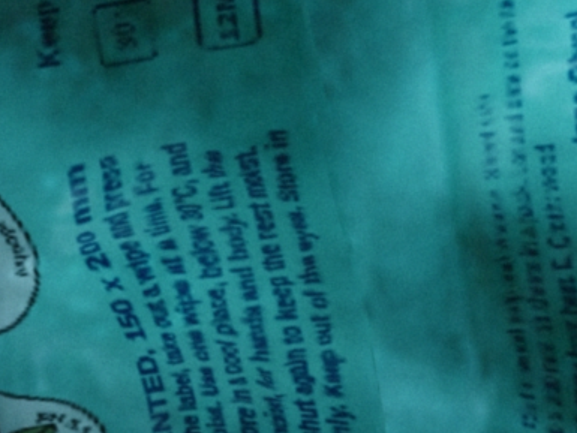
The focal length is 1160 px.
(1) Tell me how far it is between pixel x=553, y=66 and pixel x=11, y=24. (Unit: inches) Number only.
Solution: 1.5
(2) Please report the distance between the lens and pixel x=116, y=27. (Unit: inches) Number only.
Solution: 3.1
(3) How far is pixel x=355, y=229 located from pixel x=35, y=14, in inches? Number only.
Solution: 1.1
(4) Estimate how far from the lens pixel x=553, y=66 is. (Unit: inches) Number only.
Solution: 2.9
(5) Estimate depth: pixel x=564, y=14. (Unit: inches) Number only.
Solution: 2.8
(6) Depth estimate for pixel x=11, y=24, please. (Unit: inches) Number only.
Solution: 3.2
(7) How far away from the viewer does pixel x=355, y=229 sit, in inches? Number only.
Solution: 3.2
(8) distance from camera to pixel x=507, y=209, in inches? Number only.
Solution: 3.1
